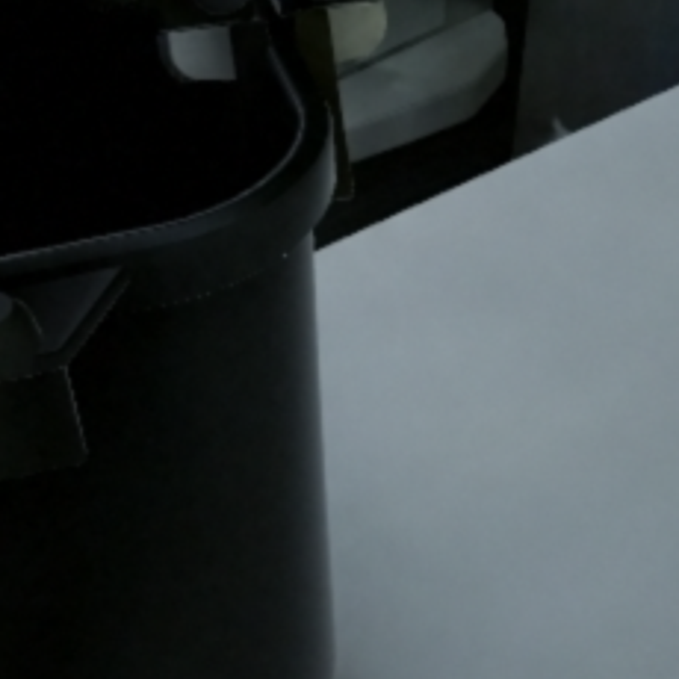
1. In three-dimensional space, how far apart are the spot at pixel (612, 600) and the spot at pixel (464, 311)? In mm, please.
136 millimetres
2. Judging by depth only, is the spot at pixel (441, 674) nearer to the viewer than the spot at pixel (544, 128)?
Yep
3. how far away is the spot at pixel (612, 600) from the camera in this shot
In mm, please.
403 millimetres
